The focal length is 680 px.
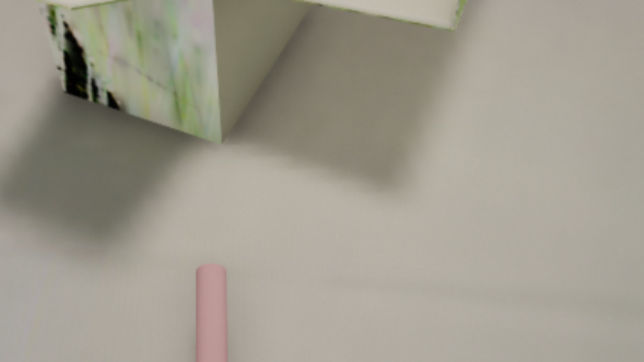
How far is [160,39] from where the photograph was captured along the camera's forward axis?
23.8 centimetres

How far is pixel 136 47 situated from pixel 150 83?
0.018 m

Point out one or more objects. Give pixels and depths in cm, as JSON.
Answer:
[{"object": "chalk box", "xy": [148, 42], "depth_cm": 24.1}]

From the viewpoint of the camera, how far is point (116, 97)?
272 millimetres

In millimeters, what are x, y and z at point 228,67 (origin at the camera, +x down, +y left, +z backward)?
(-42, 34, -249)

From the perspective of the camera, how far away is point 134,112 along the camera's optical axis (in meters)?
0.275

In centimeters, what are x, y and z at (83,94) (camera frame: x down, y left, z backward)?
(-3.7, 10.1, -27.9)

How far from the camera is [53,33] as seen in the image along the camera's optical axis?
0.842 ft

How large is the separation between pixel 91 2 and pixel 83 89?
12.9cm

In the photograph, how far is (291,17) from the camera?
30.6 cm

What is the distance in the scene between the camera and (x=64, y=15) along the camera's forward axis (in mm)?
247

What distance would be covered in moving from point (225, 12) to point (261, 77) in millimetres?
64

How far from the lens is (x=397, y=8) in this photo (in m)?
0.202

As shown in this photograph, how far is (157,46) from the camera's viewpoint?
0.790 ft
